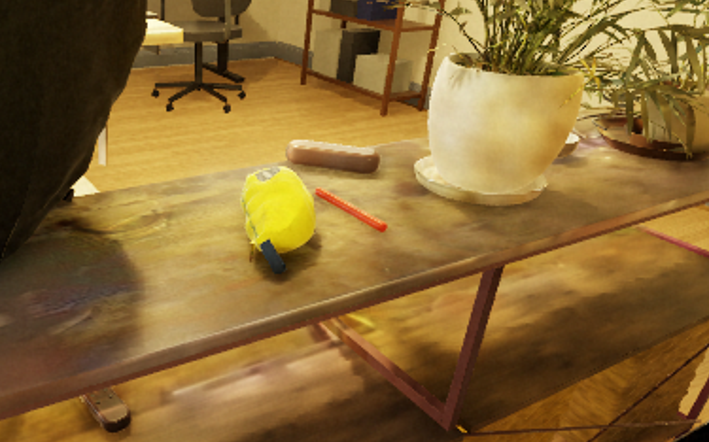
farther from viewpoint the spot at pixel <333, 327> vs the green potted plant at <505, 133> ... the spot at pixel <333, 327>
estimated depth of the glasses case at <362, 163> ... 90.2 centimetres
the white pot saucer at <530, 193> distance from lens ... 86.3 centimetres
